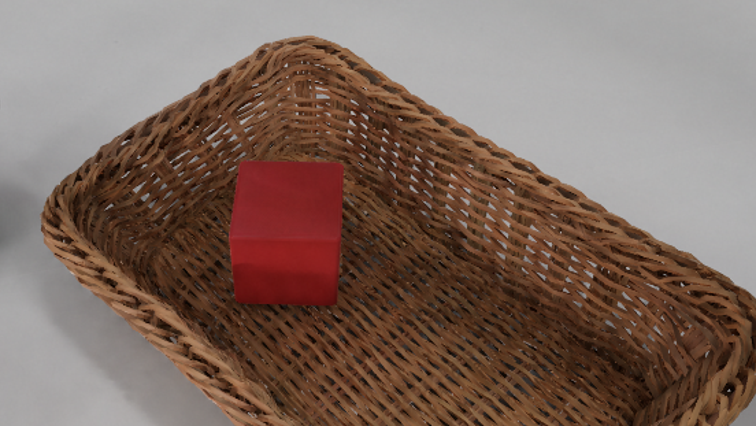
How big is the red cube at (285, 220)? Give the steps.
Actual size ≈ 6.7 cm
Opposite edges: (283, 303), (287, 161)
Apparent size = sqrt((287 - 283)^2 + (303 - 161)^2) = 142 px
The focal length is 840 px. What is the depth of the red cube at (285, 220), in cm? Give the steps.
Distance = focal length * actual size / apparent size = 840 * 6.7 / 142 = 39.6 cm
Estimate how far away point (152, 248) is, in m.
0.441
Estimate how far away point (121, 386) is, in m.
0.408
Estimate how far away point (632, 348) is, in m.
0.377
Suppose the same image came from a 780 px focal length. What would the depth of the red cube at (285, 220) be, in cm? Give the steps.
Distance = focal length * actual size / apparent size = 780 * 6.7 / 142 = 36.8 cm
